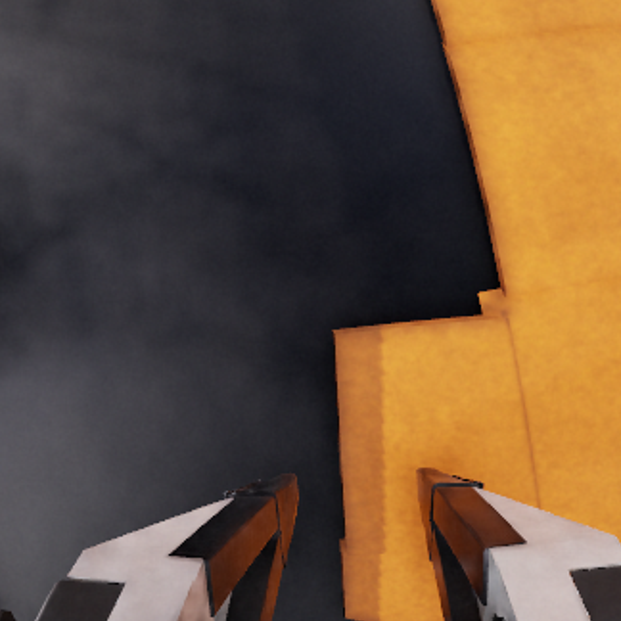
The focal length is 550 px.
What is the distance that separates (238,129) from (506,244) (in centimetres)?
9.2

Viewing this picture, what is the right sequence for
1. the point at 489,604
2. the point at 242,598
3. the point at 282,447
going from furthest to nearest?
the point at 282,447
the point at 242,598
the point at 489,604

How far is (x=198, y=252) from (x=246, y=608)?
11.4 centimetres

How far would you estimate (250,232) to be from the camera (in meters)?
0.177

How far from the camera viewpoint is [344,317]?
0.171 metres

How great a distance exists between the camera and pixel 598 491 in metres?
0.147

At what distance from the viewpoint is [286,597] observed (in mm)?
187

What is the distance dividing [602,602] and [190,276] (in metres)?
0.156

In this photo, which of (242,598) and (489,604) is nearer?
(489,604)

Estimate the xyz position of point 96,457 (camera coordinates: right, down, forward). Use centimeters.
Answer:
(-8.7, 5.6, 20.5)

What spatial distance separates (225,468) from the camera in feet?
0.617

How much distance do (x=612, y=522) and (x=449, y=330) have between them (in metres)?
0.082

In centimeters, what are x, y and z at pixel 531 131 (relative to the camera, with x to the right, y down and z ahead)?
(6.2, -5.4, 14.5)

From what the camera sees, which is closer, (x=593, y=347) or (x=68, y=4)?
(x=593, y=347)

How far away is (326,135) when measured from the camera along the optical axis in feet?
0.547

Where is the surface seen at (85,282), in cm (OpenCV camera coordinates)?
(-8.5, -1.3, 19.7)

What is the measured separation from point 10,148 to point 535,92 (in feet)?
0.647

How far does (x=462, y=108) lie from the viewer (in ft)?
0.494

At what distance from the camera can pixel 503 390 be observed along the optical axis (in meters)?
0.154

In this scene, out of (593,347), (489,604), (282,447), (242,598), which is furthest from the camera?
(282,447)

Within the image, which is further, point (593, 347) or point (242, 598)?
point (593, 347)

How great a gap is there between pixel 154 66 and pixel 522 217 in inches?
5.31

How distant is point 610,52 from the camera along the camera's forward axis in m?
0.135
